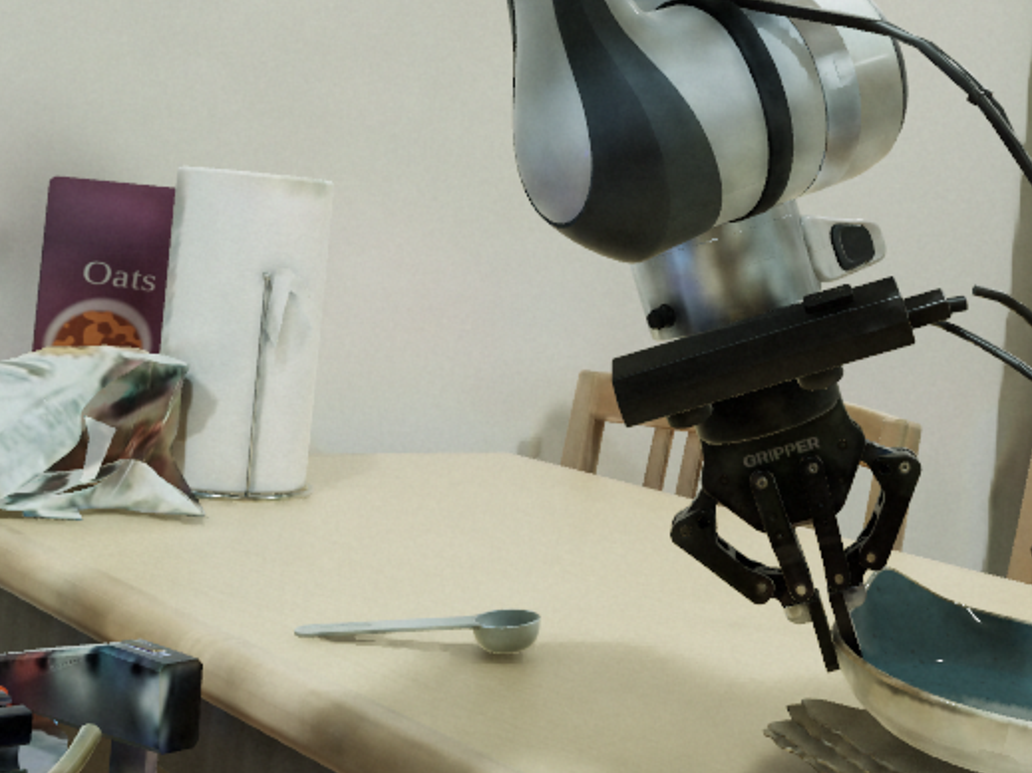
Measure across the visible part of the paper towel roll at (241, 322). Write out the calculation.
Actual span ≈ 28.1 cm
Edge pixels: (225, 492), (256, 173)
Span in the image = sqrt((256 - 225)^2 + (492 - 173)^2) = 321 px
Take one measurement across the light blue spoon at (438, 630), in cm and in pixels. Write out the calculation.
Actual span ≈ 15.0 cm
Edge pixels: (294, 630), (538, 630)
Span in the image = 538 - 294 = 244 px
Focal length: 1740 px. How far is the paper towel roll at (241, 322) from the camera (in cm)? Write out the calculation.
Distance = focal length * actual span / span in the image = 1740 * 28.1 / 321 = 152.3 cm
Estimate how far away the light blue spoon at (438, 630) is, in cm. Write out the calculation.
Distance = focal length * actual span / span in the image = 1740 * 15.0 / 244 = 107.0 cm
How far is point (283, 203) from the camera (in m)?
1.532
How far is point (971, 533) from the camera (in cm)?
272.8
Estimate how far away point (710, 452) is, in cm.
85.2
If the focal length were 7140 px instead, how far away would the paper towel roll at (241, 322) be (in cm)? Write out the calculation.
Distance = focal length * actual span / span in the image = 7140 * 28.1 / 321 = 625.0 cm
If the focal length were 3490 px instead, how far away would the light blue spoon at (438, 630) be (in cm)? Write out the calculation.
Distance = focal length * actual span / span in the image = 3490 * 15.0 / 244 = 214.5 cm
